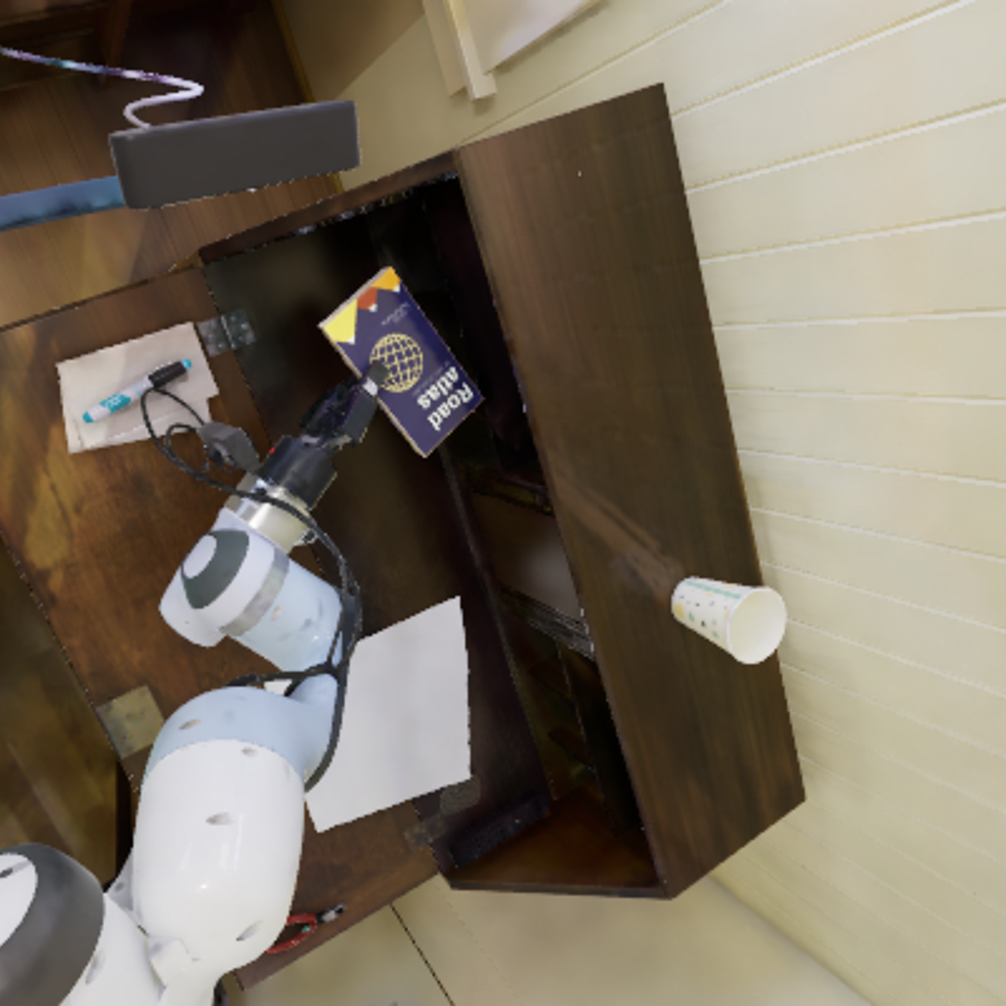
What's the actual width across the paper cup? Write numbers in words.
seventy-seven millimetres

